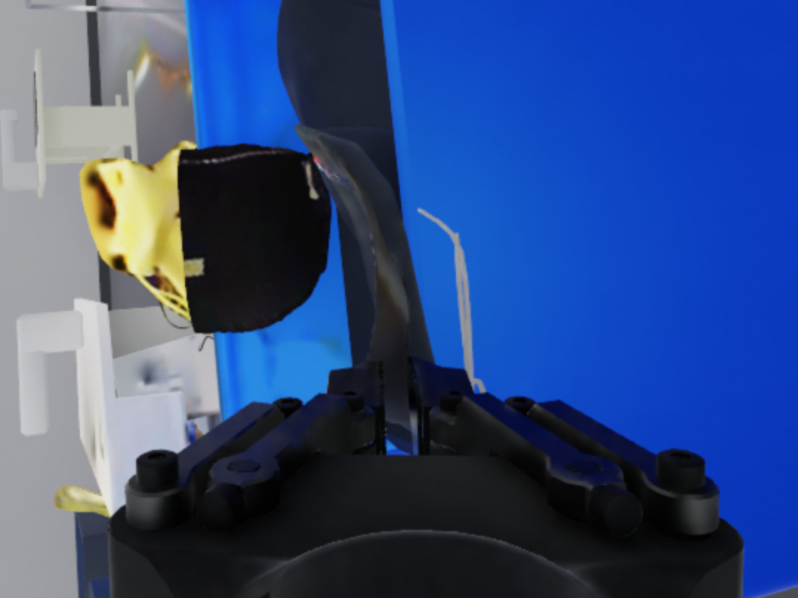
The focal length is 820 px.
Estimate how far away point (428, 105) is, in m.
0.394
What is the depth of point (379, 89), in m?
0.566
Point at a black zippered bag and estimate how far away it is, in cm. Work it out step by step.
Position in the image: (252, 228)
Endpoints: (250, 143), (263, 328)
Size in pixels = √((263 - 250)² + (328 - 143)²) = 185 px
Physical size ≈ 17.1 cm
Distance from the camera = focal length · physical size / size in pixels = 820 · 17.1 / 185 = 75.8 cm
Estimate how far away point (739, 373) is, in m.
0.431
